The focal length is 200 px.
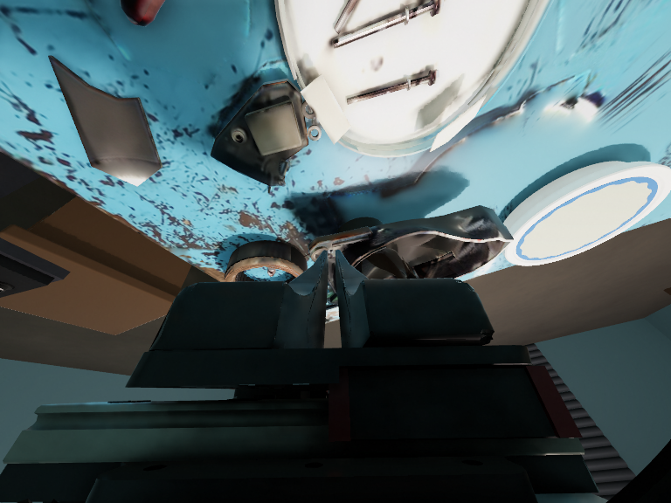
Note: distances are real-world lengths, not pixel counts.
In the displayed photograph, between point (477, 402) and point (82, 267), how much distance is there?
2.174 feet

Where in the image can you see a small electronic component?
(281, 123)

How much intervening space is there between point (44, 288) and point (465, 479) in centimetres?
78.1

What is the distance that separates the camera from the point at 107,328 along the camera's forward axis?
59.4 centimetres

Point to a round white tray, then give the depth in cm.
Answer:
(480, 58), 14.8 cm

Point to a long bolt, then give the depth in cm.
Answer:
(432, 79), 14.7 cm

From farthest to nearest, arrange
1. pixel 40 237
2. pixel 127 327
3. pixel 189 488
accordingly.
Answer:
pixel 127 327
pixel 40 237
pixel 189 488

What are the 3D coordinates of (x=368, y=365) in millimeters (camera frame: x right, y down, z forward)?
(5, 16, 28)

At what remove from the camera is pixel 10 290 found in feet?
0.79

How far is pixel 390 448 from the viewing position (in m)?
0.03

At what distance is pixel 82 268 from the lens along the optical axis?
0.41 m

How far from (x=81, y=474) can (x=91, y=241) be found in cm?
67.1

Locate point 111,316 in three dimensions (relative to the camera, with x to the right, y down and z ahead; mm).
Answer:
(-616, 179, 551)

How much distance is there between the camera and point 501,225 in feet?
0.64

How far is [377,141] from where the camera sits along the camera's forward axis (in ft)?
0.60

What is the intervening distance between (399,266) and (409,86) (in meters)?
0.14

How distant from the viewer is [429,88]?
0.16 metres

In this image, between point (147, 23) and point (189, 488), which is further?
point (147, 23)

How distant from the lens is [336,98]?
0.510 feet

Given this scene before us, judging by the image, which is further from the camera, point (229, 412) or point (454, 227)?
point (454, 227)

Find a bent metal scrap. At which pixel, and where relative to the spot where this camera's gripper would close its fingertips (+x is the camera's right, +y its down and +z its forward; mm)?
(125, 120), offset (-153, -95, 4)
